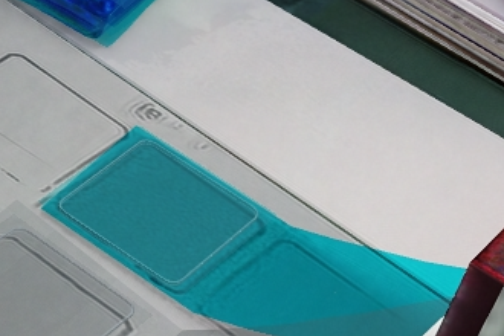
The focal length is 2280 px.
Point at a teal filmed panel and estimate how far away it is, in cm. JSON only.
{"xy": [141, 214], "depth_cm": 160.0}
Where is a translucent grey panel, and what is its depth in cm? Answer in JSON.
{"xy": [35, 304], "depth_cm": 150.6}
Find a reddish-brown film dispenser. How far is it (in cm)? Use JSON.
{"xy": [408, 324], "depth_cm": 136.5}
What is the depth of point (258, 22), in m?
1.834
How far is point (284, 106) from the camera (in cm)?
175.4
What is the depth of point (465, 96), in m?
1.825
